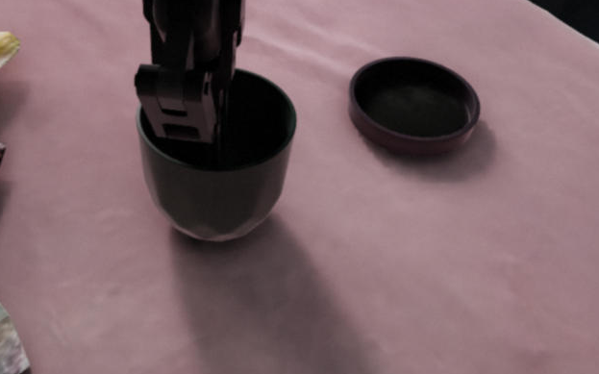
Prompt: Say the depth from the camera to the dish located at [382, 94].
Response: Around 19.0 inches.

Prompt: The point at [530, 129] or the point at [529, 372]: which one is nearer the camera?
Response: The point at [529, 372].

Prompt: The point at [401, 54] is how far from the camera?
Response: Around 20.6 inches.

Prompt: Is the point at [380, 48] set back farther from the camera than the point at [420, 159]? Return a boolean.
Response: True

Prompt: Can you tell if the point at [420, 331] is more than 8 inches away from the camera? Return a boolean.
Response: True

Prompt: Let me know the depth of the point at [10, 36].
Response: Around 18.4 inches.

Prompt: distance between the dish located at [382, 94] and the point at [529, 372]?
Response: Around 8.0 inches.

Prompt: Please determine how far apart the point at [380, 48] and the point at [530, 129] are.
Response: Around 4.7 inches.

